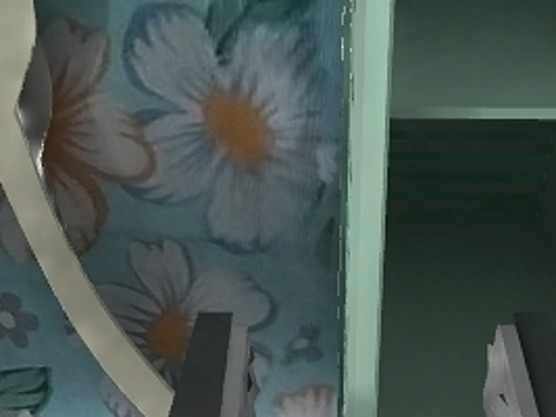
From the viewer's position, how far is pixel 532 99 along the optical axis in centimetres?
11.3

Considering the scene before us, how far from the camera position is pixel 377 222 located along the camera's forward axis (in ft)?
0.302

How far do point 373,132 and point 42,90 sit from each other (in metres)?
0.168

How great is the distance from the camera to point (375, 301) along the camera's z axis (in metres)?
0.096

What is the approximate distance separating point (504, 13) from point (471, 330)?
69mm

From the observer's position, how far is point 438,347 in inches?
6.89

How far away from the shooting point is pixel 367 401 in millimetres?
101

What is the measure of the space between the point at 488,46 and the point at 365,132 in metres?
0.066

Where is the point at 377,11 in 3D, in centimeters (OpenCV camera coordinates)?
(1.0, -2.0, 8.3)

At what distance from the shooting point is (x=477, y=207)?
23.7cm

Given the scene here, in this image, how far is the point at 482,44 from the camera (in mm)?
146

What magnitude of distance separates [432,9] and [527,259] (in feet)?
0.238

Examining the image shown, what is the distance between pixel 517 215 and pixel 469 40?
0.350ft

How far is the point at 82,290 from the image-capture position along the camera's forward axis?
23.4 centimetres

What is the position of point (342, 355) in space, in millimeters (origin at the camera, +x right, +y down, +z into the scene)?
(19, 43, 241)

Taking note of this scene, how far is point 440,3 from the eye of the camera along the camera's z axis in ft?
0.620

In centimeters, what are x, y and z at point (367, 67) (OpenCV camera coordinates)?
(0.9, -1.4, 8.6)
